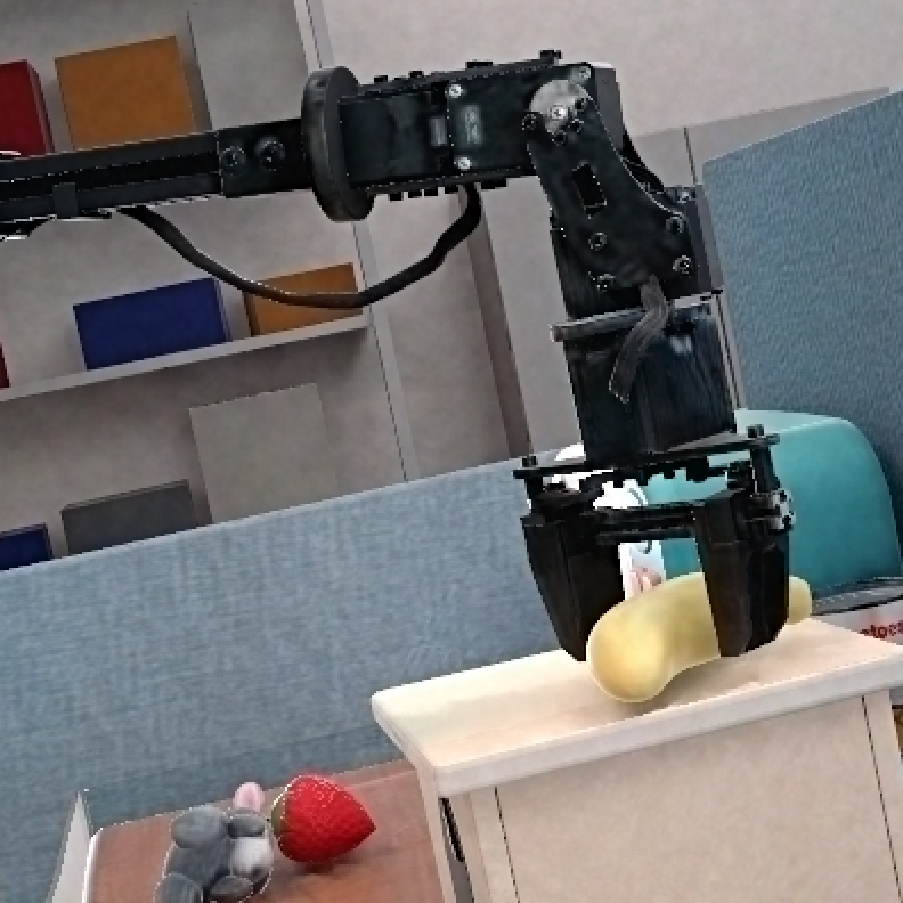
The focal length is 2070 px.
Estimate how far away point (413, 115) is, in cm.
63.6
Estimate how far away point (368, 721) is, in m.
1.171
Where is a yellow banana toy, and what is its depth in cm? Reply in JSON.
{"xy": [676, 612], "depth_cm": 63.4}
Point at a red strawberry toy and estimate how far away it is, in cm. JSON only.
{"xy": [313, 826], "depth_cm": 91.2}
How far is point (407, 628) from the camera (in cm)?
118.5
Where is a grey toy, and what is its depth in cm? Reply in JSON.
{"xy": [190, 881], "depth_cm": 88.0}
